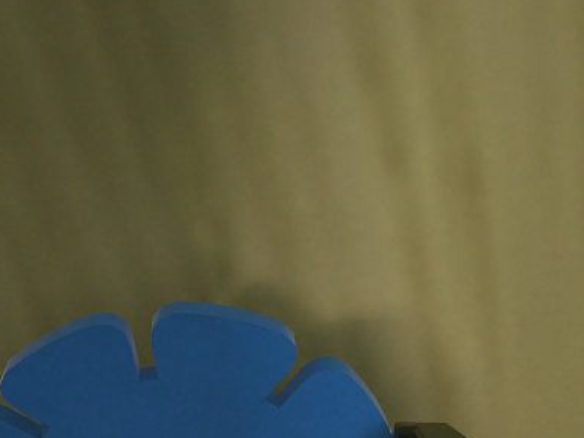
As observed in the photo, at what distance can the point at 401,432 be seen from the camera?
0.088 metres

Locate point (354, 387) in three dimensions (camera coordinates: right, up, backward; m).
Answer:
(0.005, -0.015, -0.086)

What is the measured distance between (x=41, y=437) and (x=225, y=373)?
18 millimetres

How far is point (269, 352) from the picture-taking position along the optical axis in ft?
0.274

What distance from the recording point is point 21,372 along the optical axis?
0.082 m

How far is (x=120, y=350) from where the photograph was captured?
82 millimetres

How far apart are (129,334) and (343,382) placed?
0.019 meters

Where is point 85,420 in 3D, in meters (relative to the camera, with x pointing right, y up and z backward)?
(-0.018, -0.018, -0.085)

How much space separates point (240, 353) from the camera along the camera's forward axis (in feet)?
0.273

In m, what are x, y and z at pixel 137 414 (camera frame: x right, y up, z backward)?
(-0.014, -0.017, -0.085)

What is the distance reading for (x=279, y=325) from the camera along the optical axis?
8.4cm

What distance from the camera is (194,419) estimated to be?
0.282 ft

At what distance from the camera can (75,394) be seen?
0.084 metres

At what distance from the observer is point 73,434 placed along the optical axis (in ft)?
0.280
